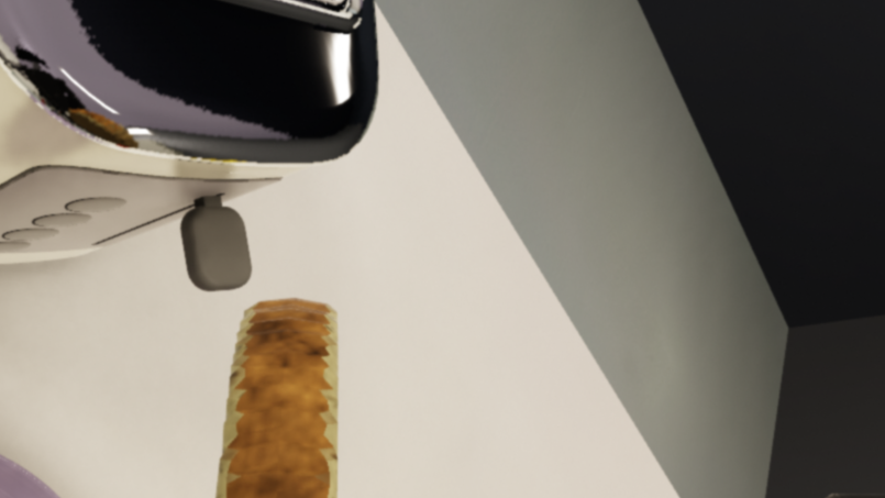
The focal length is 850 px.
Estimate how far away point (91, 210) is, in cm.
27.2
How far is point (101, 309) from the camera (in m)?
0.396
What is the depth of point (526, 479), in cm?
63.8
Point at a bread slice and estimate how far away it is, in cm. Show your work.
Location: (257, 480)
Edges: (219, 463), (337, 465)
Size in the image = √((337 − 219)² + (465 − 463)²) = 118 px
Actual size ≈ 2.0 cm
Depth = focal length × actual size ÷ size in the image = 850 × 2.0 ÷ 118 = 14.4 cm
